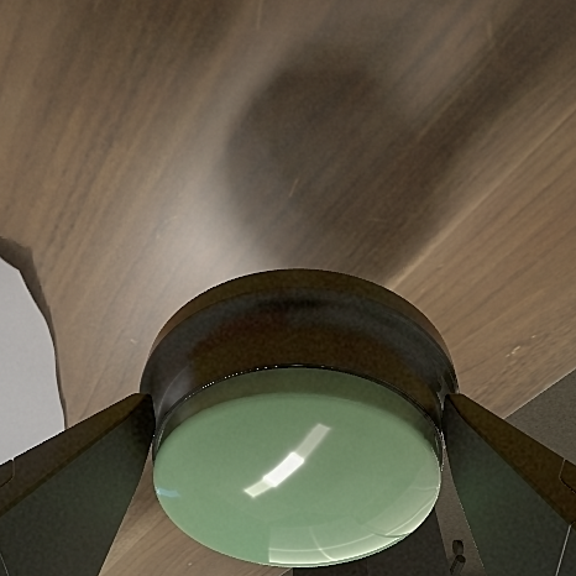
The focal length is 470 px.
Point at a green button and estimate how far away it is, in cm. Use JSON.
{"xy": [347, 397], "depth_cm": 9.5}
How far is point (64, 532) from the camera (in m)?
0.083
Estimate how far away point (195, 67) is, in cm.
16.0
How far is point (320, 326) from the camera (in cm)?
10.6
